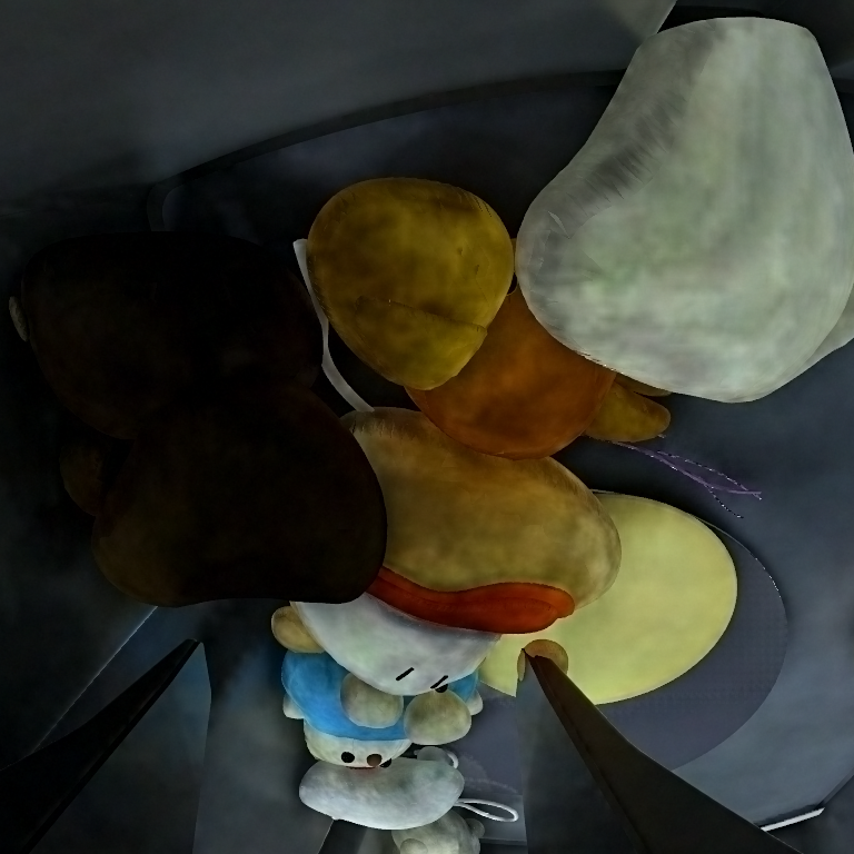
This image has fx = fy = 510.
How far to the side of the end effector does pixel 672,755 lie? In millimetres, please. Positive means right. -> 100
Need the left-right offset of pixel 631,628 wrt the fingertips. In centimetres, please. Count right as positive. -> 6.1
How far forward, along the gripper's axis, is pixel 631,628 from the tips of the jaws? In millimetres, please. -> 29
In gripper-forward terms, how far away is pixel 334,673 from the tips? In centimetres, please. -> 2.9
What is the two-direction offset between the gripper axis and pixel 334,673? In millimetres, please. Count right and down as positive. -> -8, 17
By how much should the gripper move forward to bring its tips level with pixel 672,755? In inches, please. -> 2.0
